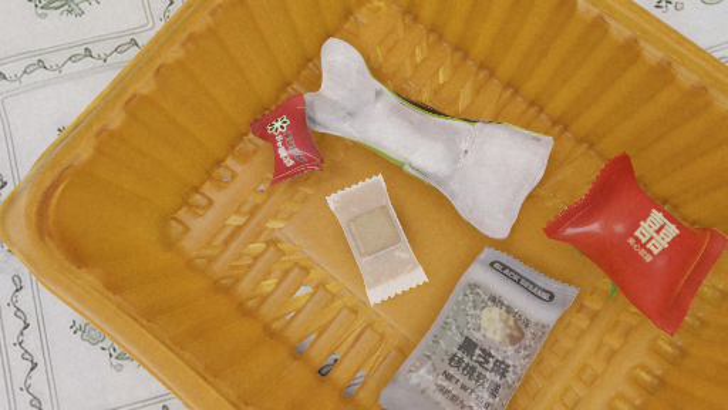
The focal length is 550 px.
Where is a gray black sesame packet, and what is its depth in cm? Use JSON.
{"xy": [506, 336], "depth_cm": 22.6}
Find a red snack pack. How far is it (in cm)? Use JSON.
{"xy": [606, 215], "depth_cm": 21.0}
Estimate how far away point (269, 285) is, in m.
0.254
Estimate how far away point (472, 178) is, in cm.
24.1
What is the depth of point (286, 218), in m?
0.259
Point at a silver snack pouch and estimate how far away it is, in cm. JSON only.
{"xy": [495, 195], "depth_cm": 24.7}
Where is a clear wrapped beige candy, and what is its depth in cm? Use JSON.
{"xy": [354, 204], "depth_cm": 24.5}
